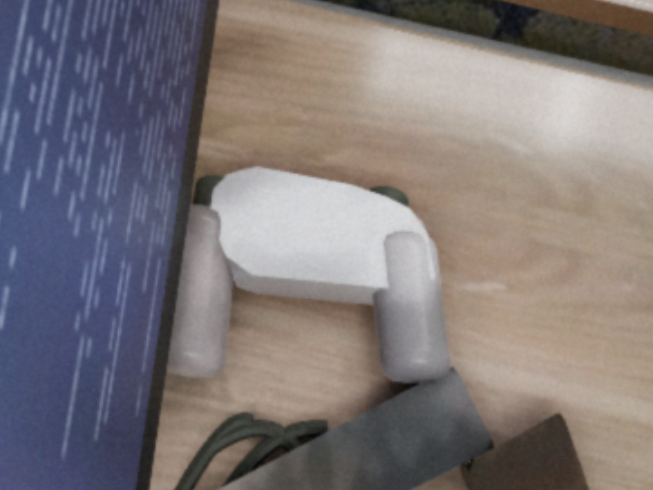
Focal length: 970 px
**For my depth test, please say which of the dark brown block @ [530, 485] and the surface at [339, 76] is the farther object.**
the surface at [339, 76]

**For my depth test, please say which of the surface at [378, 329] and the surface at [511, 35] is the farther object.**
the surface at [511, 35]

**what's the real distance the dark brown block @ [530, 485] to the white game controller @ [378, 263]
Answer in centimetres.**
13.9 cm

**Camera distance of the surface at [652, 93], in centimetres?**
58.0 cm

**The white game controller @ [378, 263] is how far from the camera, in centimetres?**
51.0 cm

**Find the distance between the surface at [511, 35] and the surface at [563, 165]. Answer in centimetres.**
102.0 cm

**How far is the surface at [165, 434] from where the picture was taken, in centimetres?**
51.8 cm

**Estimate the camera's range to the surface at [397, 85]. Answer in centimetres.**
58.2 cm

